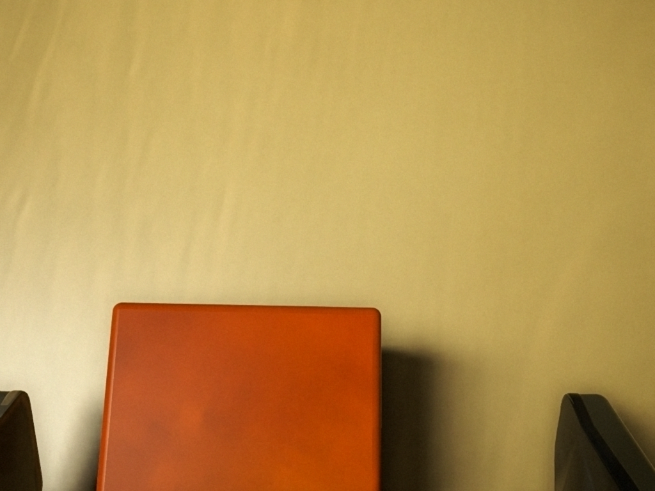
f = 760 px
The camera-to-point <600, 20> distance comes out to seventeen centimetres.
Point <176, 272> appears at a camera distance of fifteen centimetres.
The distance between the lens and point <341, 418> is eleven centimetres.
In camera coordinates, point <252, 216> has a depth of fifteen centimetres.
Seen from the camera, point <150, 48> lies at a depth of sixteen centimetres.
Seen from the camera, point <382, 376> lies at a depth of fifteen centimetres.
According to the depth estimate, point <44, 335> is fifteen centimetres from the camera.
